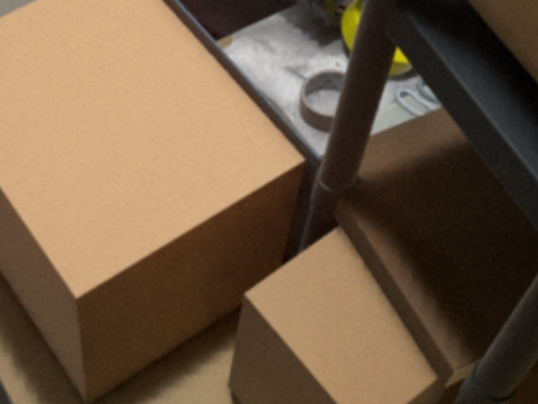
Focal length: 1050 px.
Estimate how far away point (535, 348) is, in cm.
90.1
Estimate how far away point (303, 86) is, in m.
1.55
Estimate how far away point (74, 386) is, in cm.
131.7
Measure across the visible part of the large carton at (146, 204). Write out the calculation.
True size ~ 46.1 cm
Opposite edges: (19, 9), (219, 317)
Size in pixels = sqrt((219 - 19)**2 + (317 - 9)**2) = 367 px
